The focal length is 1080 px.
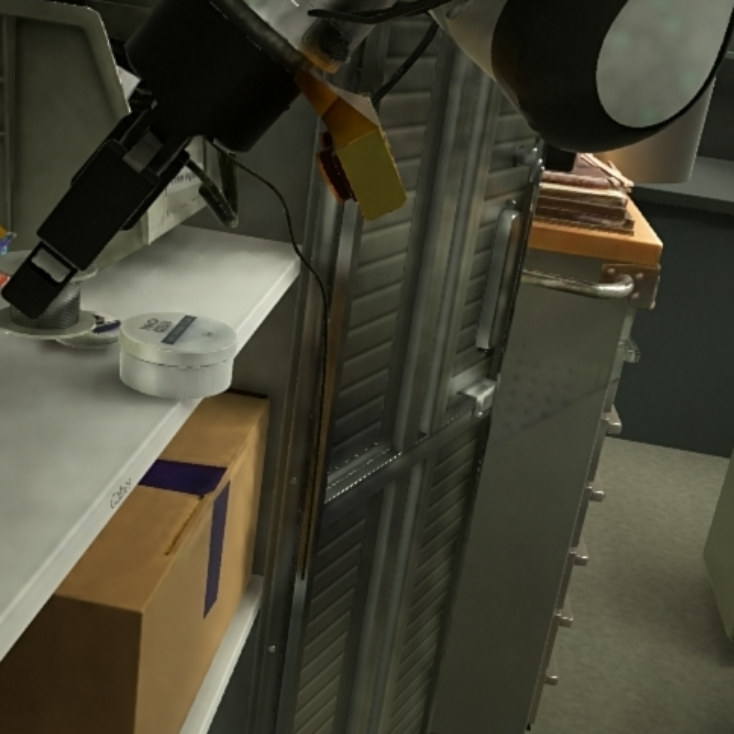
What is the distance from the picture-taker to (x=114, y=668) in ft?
2.103

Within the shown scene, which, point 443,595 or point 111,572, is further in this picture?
point 443,595

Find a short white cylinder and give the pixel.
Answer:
(147, 378)

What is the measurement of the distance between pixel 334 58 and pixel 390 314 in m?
0.530

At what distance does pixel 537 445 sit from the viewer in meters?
1.454

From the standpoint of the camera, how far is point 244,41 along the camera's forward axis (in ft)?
1.547

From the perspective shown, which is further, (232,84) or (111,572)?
(111,572)

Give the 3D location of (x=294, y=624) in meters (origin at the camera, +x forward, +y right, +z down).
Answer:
(0.989, -0.067, 0.238)

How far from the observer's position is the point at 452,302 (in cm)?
108.4

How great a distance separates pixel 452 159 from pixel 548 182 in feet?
1.474

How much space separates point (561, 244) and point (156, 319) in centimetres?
83.8

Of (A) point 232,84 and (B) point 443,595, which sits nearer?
(A) point 232,84

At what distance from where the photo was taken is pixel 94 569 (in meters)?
0.660

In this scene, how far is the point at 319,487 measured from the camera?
936 mm

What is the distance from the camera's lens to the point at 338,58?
47.5 centimetres

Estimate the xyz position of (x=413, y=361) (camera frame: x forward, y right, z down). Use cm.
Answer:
(104.8, 4.5, -0.5)

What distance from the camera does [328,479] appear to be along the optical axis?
97.9 cm

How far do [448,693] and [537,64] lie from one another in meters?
1.310
